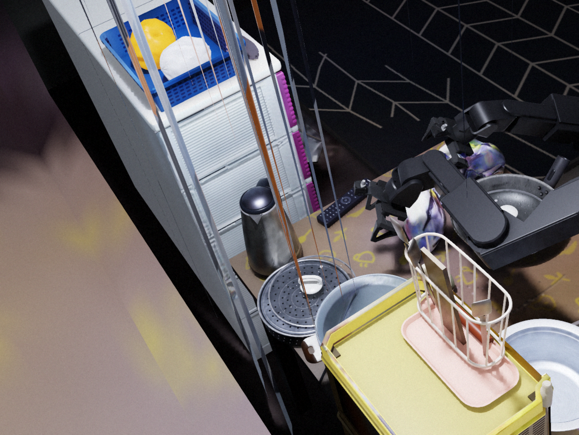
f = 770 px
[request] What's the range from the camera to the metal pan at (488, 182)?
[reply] 2.0 meters
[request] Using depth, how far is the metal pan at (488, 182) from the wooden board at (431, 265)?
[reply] 1.0 meters
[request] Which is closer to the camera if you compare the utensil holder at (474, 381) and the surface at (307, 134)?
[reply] the utensil holder at (474, 381)
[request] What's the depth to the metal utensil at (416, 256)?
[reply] 1.2 meters
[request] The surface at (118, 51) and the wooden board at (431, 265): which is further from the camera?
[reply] the surface at (118, 51)
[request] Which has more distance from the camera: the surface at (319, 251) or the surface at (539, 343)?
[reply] the surface at (319, 251)
